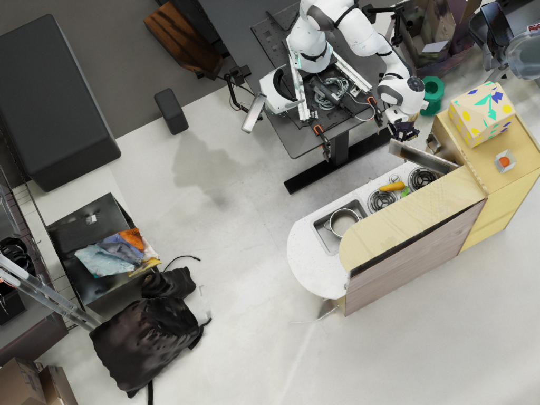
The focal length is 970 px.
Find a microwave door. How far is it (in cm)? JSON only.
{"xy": [399, 147], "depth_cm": 391.8}
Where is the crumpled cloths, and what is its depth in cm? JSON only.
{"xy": [115, 255], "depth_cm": 427.5}
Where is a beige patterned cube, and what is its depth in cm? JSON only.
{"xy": [481, 117], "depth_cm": 367.0}
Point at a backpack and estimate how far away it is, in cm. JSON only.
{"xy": [145, 344], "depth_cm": 434.2}
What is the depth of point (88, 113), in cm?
471.5
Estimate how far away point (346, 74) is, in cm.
420.7
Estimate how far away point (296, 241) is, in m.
4.207
